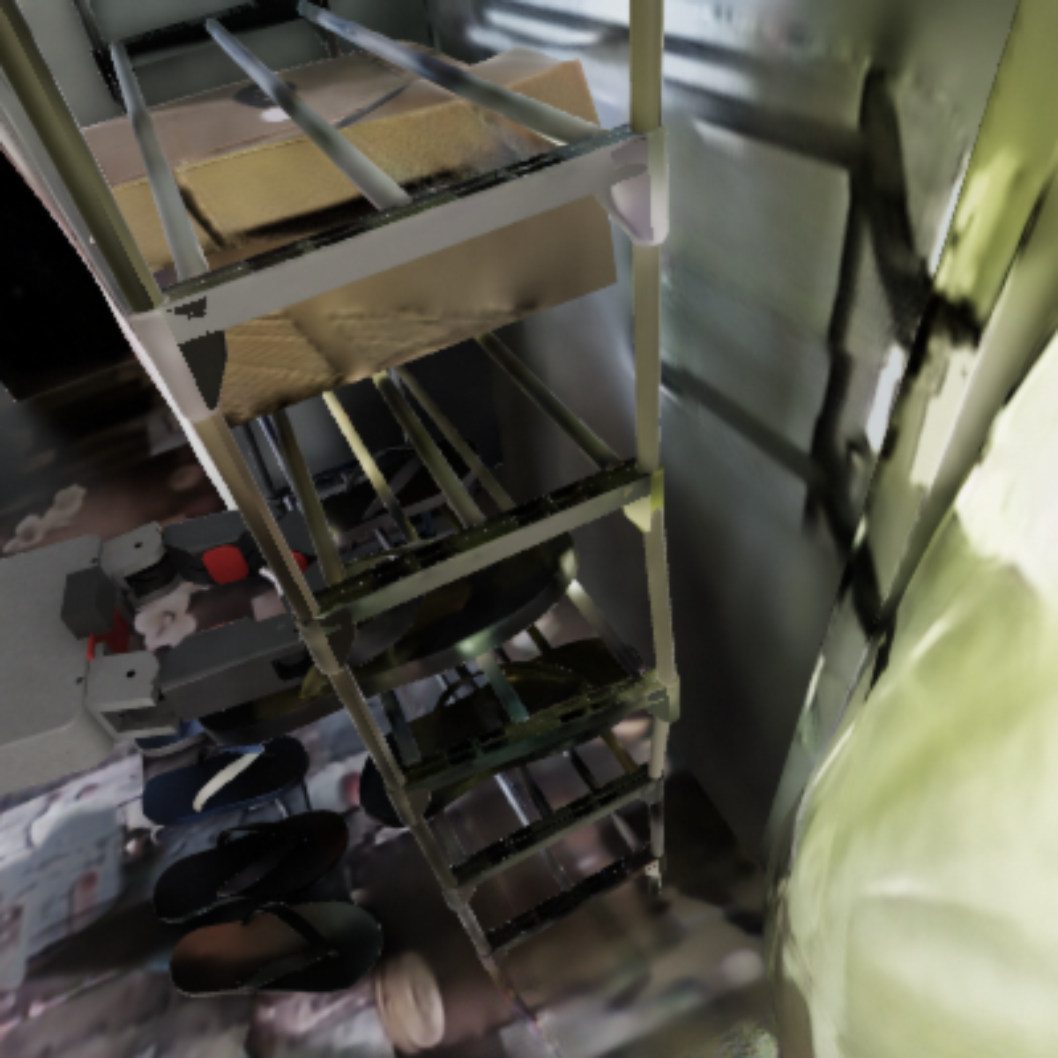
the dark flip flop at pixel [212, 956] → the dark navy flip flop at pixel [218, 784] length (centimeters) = 19.6
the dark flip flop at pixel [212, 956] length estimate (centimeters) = 24.8
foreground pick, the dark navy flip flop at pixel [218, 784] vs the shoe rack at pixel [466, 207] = shoe rack
